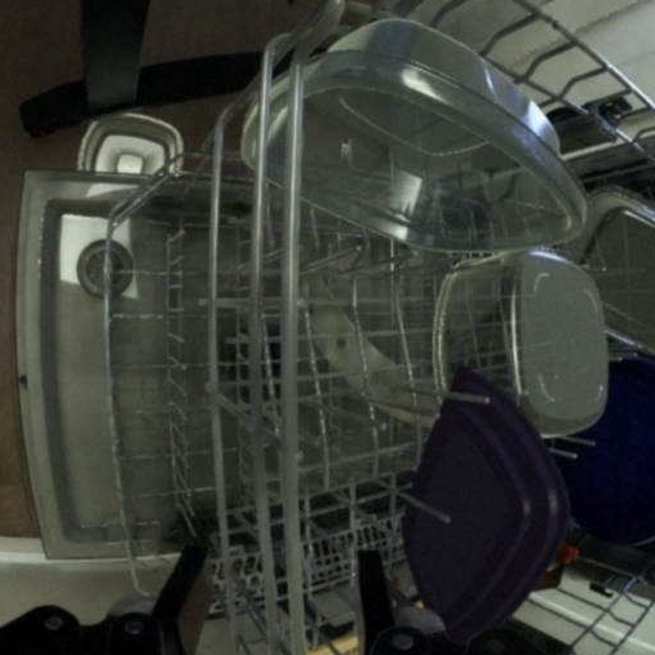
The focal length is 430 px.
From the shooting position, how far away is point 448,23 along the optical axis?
0.653 metres

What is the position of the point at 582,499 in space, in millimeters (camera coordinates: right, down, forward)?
(264, 188, 377)

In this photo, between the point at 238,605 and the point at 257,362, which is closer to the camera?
the point at 257,362

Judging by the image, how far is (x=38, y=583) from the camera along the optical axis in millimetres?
524

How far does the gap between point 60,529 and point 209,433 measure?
0.284 metres

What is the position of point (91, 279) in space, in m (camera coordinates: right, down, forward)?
(-0.331, -0.059, 0.538)

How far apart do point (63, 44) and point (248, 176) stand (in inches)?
19.38

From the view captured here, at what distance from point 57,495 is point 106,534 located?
0.100 metres

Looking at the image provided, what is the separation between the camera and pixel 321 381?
2.426 feet

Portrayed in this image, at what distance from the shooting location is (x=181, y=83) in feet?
2.131

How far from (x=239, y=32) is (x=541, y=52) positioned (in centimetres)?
64.4

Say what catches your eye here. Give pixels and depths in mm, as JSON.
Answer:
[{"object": "clear container", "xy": [470, 181], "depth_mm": 275}]

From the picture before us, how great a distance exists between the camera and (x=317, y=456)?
745 millimetres

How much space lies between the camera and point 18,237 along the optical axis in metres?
0.483

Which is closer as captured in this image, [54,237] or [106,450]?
[54,237]

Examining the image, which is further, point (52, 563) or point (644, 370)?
point (52, 563)

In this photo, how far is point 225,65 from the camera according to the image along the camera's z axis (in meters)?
0.682

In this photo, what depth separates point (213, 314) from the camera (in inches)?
8.68
